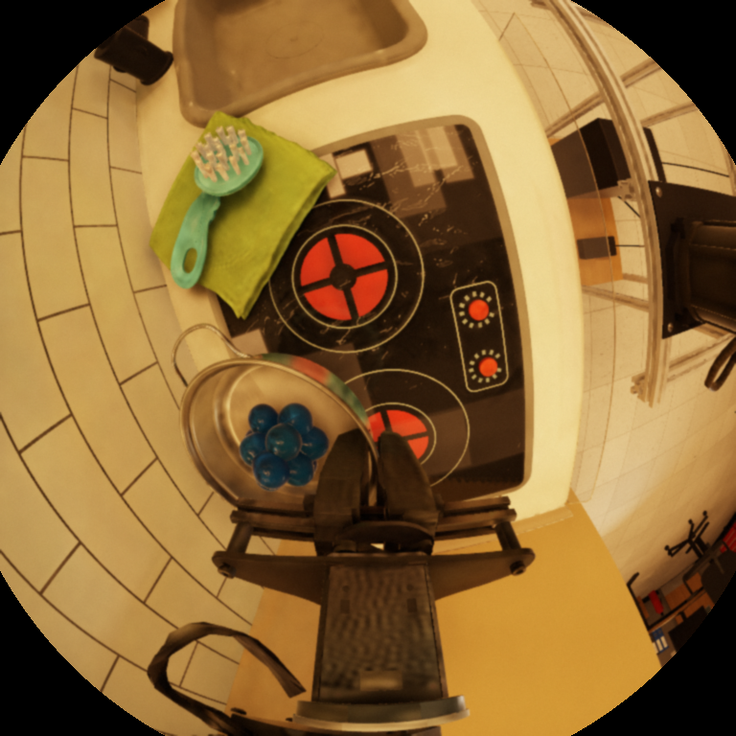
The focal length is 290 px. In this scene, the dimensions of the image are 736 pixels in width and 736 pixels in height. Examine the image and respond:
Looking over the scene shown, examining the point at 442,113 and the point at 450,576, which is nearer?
the point at 450,576

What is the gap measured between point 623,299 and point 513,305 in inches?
22.88

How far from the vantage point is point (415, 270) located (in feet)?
0.510

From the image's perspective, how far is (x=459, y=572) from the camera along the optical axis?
0.222 ft

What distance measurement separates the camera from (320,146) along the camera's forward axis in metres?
0.135

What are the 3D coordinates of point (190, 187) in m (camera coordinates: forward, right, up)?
(0.135, -0.113, 0.115)

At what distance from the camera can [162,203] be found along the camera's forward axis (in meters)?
0.149

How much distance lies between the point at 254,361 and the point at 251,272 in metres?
0.082

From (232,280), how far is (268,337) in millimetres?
43

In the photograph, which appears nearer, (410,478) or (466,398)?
(410,478)

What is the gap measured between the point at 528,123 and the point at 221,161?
0.184 metres

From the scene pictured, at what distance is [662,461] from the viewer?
3.242 feet

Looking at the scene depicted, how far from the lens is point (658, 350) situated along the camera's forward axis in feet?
0.563

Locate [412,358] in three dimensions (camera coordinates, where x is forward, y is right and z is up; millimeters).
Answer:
(174, 27, 6)

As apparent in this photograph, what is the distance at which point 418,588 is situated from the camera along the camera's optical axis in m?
0.058

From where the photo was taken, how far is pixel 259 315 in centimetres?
17.1

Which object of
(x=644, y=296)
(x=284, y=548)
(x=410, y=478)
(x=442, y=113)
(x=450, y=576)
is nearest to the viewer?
(x=450, y=576)

